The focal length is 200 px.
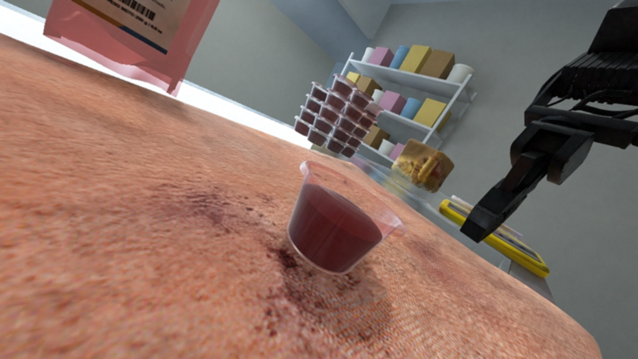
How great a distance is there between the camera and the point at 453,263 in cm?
14.6

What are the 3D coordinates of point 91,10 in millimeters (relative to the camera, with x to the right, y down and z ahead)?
(-155, -115, 138)

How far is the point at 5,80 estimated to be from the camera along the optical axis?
0.077 m

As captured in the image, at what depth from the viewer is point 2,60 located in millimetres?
88

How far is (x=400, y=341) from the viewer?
2.34 inches

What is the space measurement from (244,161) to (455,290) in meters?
0.137

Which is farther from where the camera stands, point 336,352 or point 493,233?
point 493,233

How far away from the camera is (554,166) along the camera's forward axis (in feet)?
0.791

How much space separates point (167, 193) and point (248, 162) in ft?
0.194

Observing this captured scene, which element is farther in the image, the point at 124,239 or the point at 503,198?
the point at 503,198

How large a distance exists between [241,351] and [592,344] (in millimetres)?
225

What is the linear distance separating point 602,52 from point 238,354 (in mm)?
489

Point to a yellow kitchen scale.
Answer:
(524,253)

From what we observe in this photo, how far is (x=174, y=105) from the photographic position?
15.0 cm

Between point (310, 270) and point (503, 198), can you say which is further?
point (503, 198)

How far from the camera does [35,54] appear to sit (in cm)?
10.8

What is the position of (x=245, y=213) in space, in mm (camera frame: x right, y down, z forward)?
(-28, 13, 78)

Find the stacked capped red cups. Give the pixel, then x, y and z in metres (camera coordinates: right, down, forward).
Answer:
(321,125), at (0.004, -0.093, 0.347)

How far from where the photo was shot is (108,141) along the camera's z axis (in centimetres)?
7.5
